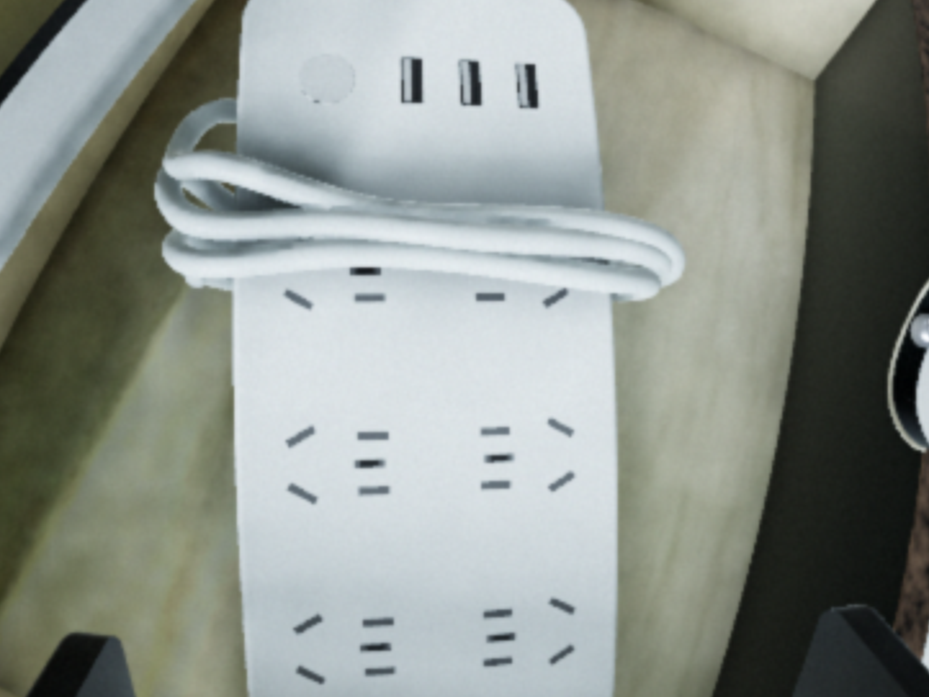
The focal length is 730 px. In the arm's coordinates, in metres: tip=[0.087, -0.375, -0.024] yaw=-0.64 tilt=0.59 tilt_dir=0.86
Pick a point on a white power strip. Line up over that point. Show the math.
White power strip: at (461, 291)
Going straight down, the gripper lands at: (431, 618)
Gap right in the image ≈ 0.005 m
Gap up in the image ≈ 0.070 m
Image right, in the arm's axes = (cos(yaw), sin(yaw)) = (cos(-0.64), sin(-0.64)) = (0.802, -0.597)
Image up, in the arm's axes = (-sin(yaw), cos(yaw)) = (0.597, 0.802)
Move = gap right × image right + gap up × image up = 0.005 × (0.802, -0.597) + 0.070 × (0.597, 0.802) = (0.046, 0.053) m
Goal = tip + move = (0.087, -0.375) + (0.046, 0.053) = (0.133, -0.322) m
Distance to move = √(0.046² + 0.053²) = 0.070 m
Lined up before the move (within 0.02 m)? 0.070 ≥ 0.02, so no
